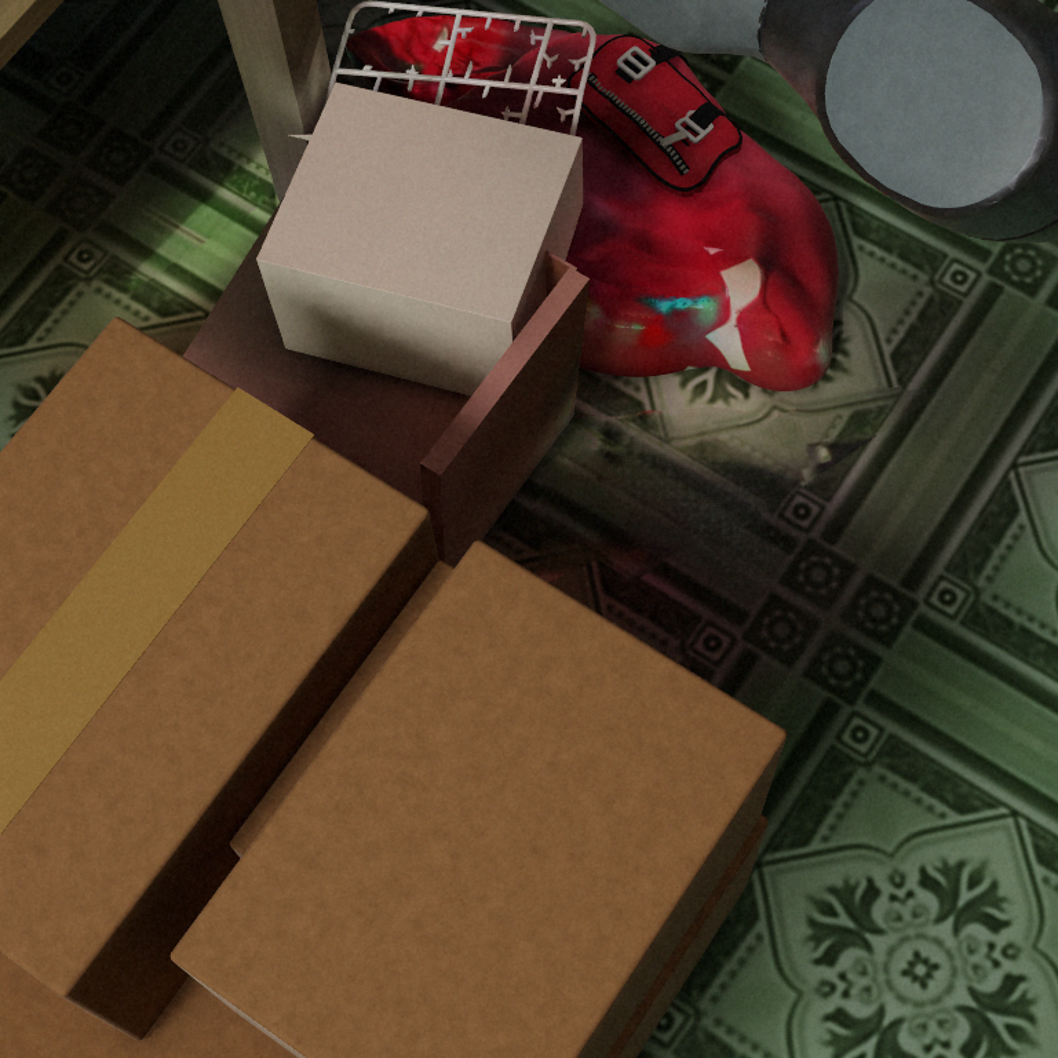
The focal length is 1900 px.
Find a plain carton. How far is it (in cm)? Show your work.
Position in the image: (456, 263)
Edges: (383, 373), (451, 108)
Span in the image = sqrt((451 - 383)^2 + (373 - 108)^2) = 274 px
Actual span: about 16.8 cm
Depth = focal length * actual span / span in the image = 1900 * 16.8 / 274 = 116.5 cm
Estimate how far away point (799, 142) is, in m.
1.368
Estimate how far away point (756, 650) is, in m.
1.224
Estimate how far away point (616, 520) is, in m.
1.263
